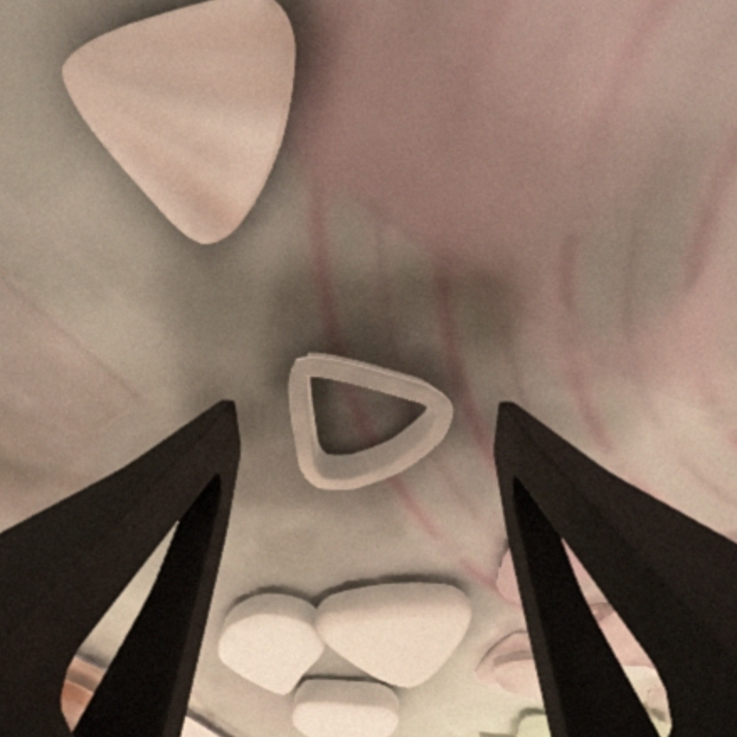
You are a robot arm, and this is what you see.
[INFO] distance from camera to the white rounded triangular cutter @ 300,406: 12 cm
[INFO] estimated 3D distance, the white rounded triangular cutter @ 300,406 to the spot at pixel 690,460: 9 cm
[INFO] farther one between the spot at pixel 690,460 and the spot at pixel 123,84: the spot at pixel 690,460
